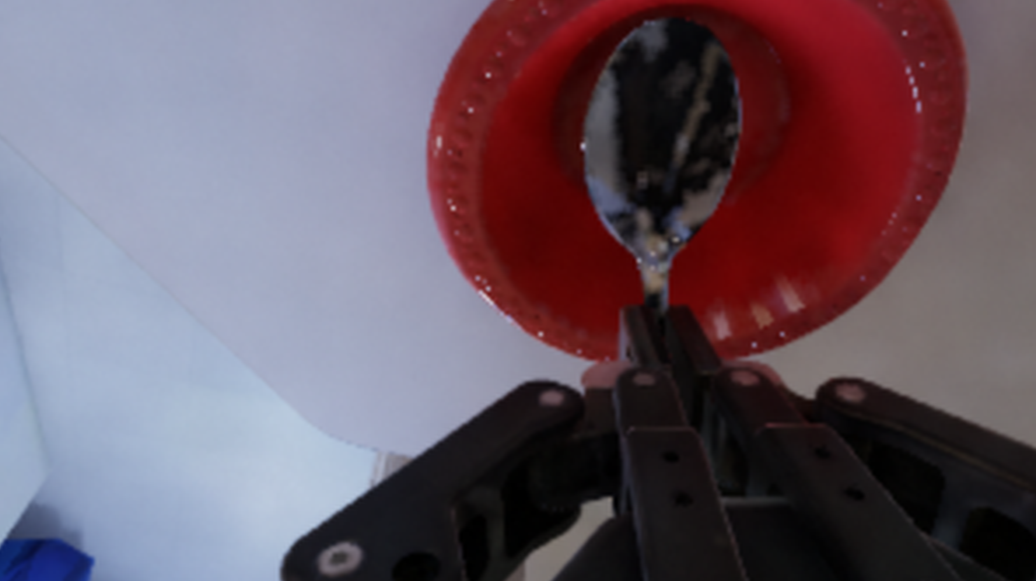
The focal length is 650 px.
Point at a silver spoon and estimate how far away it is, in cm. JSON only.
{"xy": [663, 82], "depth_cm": 14.6}
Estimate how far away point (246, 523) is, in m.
1.718
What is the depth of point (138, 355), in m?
1.314
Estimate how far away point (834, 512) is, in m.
0.084
